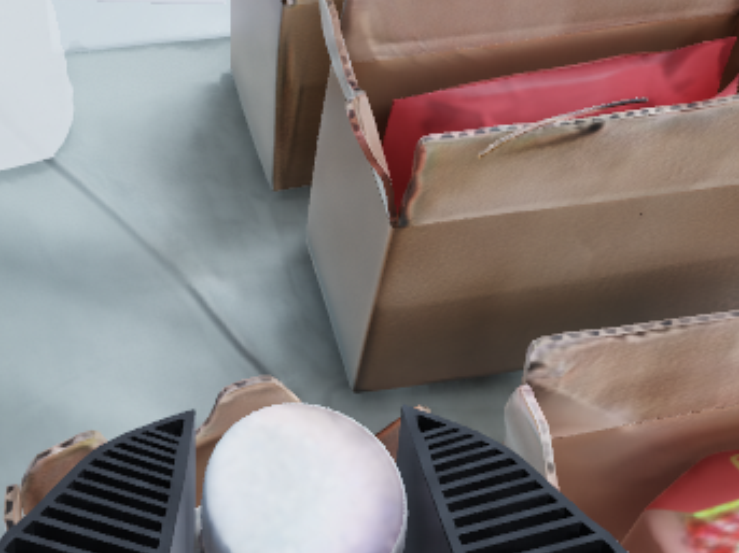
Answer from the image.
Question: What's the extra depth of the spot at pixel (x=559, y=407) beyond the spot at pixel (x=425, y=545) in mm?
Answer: 268 mm

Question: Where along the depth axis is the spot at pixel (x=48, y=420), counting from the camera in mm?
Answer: 592 mm

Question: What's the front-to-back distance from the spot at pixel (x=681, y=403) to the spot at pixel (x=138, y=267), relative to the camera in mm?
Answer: 190 mm

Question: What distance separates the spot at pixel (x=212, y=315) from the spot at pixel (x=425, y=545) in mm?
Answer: 480 mm

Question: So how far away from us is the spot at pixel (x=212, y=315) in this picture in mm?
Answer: 640 mm

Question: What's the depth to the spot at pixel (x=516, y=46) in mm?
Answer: 589 mm

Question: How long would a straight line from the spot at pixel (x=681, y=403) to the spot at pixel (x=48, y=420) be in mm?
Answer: 309 mm

